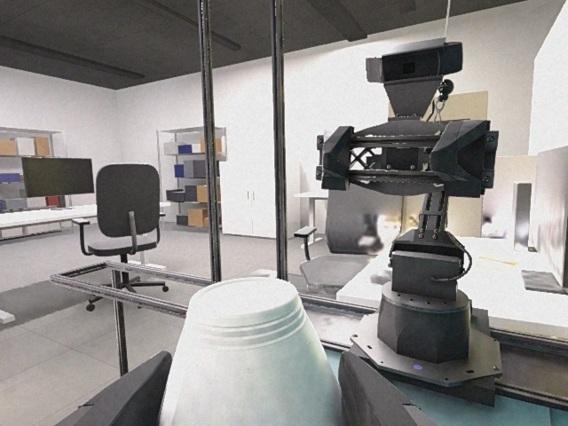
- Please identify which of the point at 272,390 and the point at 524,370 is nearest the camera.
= point at 272,390
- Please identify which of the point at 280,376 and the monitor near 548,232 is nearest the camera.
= point at 280,376
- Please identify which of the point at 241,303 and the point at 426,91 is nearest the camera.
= point at 241,303
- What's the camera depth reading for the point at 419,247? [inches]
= 20.8
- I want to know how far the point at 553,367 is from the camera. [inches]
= 20.5
